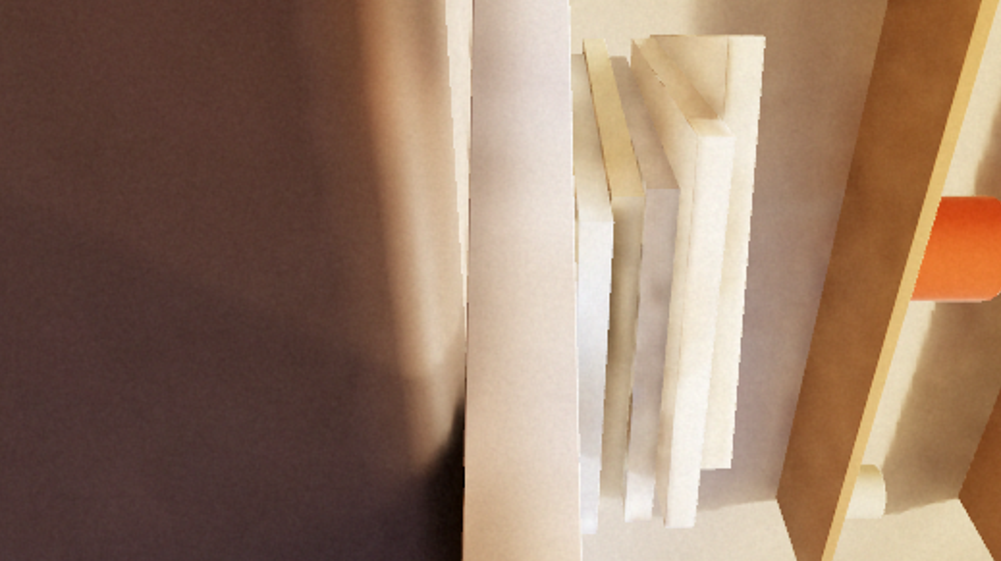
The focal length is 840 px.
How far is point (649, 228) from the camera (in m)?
0.472
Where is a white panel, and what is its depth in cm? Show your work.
Position in the image: (521, 542)
Edges: (464, 383), (578, 383)
Size in the image = 578 − 464 = 114 px
Real size ≈ 1.8 cm
Distance = focal length × real size ÷ size in the image = 840 × 1.8 ÷ 114 = 13.3 cm
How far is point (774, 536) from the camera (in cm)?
183.8
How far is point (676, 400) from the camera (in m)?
0.483
